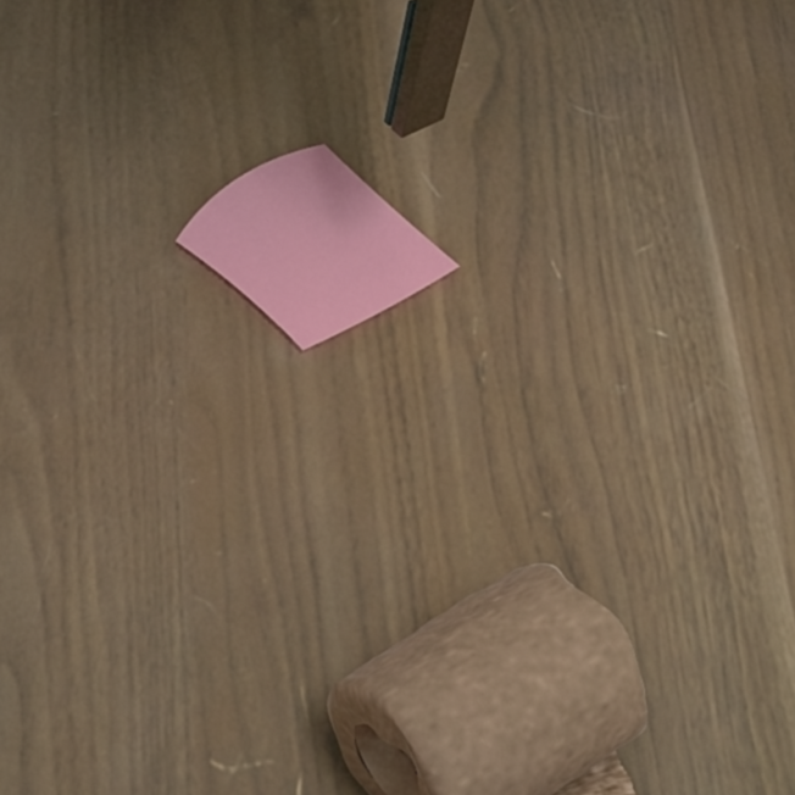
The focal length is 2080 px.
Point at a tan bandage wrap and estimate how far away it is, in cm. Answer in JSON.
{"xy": [491, 701], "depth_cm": 59.1}
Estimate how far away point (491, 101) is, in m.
0.817
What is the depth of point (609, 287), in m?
0.768
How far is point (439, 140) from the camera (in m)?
0.802
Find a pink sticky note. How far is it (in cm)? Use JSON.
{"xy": [326, 227], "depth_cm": 76.3}
